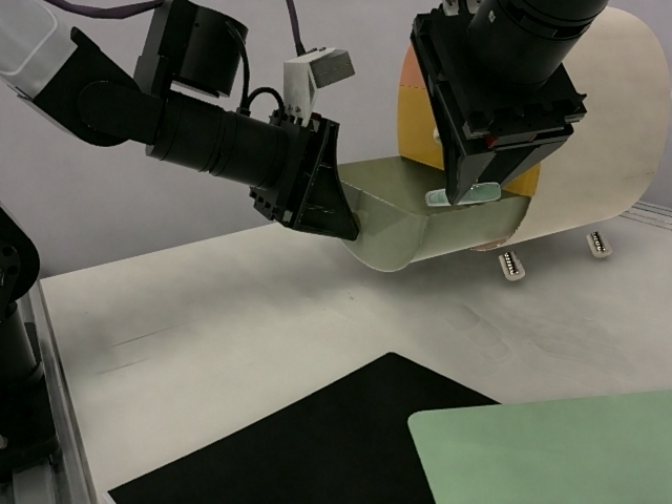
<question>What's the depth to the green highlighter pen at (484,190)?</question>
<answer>40.3 cm</answer>
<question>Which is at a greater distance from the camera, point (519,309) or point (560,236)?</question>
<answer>point (560,236)</answer>
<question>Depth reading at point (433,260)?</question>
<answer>64.8 cm</answer>
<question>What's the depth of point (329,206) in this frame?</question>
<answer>53.7 cm</answer>
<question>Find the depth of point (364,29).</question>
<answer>86.2 cm</answer>
